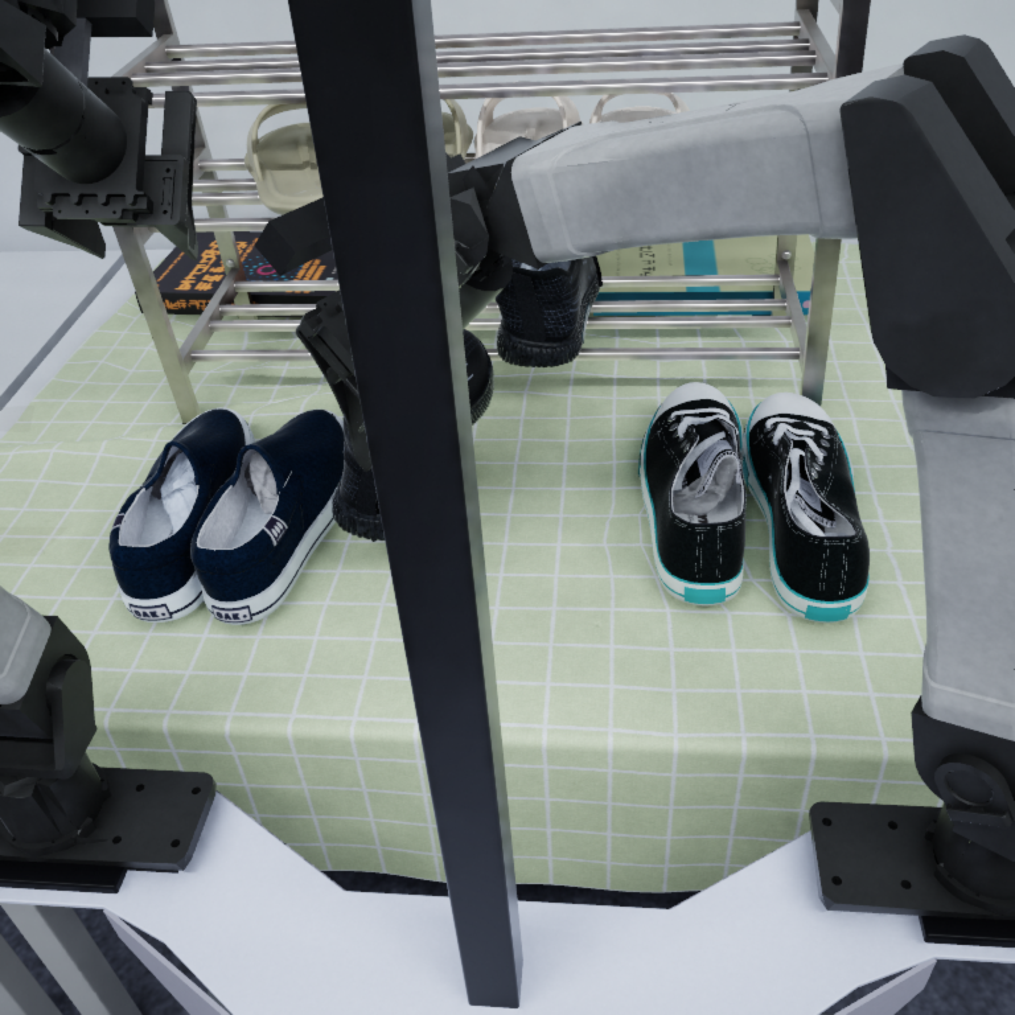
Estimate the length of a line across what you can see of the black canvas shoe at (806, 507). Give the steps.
Real size ≈ 7.6 cm
Opposite edges: (765, 519), (855, 494)
Size in pixels = √((855 − 765)² + (519 − 494)²) = 93 px
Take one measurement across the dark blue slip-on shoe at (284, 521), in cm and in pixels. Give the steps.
Real size ≈ 9.6 cm
Opposite edges: (223, 484), (319, 542)
Size in pixels = √((319 − 223)² + (542 − 484)²) = 112 px
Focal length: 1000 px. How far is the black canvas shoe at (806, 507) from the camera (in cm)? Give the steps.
Distance from the camera = focal length × real size / size in pixels = 1000 × 7.6 / 93 = 81.7 cm
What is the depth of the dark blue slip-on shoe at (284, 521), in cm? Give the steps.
Distance from the camera = focal length × real size / size in pixels = 1000 × 9.6 / 112 = 85.7 cm
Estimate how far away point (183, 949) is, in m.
0.614
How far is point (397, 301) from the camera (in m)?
0.287
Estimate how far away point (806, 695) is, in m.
0.736
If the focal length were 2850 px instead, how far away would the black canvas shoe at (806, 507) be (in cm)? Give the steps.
Distance from the camera = focal length × real size / size in pixels = 2850 × 7.6 / 93 = 232.9 cm
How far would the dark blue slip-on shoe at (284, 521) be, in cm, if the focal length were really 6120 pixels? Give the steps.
Distance from the camera = focal length × real size / size in pixels = 6120 × 9.6 / 112 = 524.6 cm
